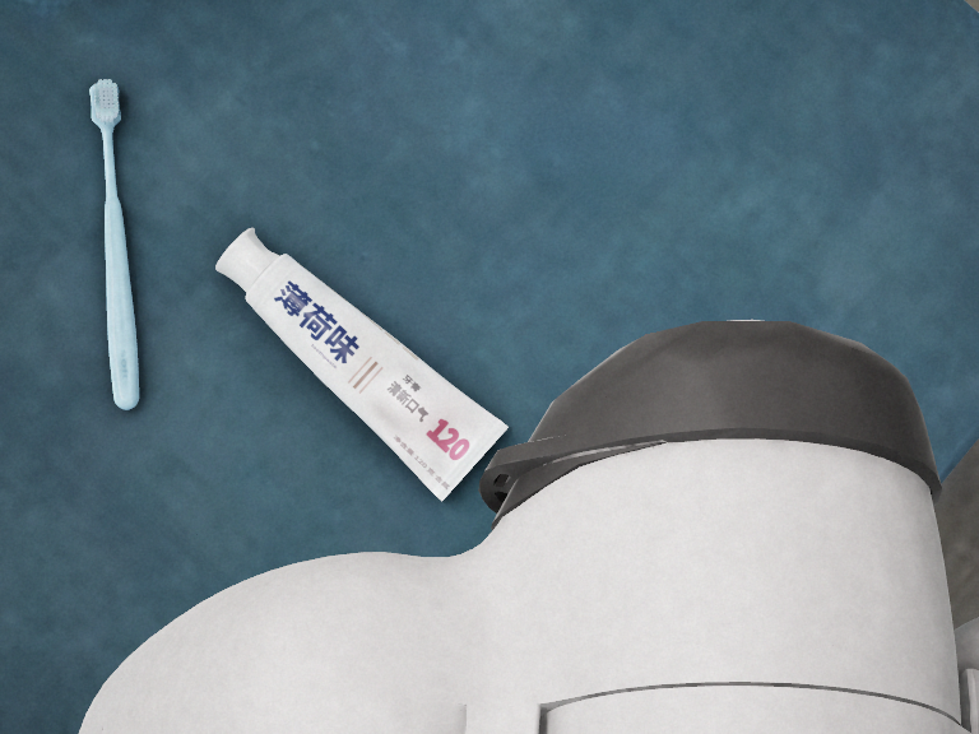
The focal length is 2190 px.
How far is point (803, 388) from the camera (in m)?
0.550
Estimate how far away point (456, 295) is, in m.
1.231
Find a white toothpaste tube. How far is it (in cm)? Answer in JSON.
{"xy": [344, 345], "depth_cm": 119.2}
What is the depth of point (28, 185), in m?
1.227
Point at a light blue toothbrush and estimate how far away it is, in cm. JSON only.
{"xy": [126, 334], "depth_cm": 120.4}
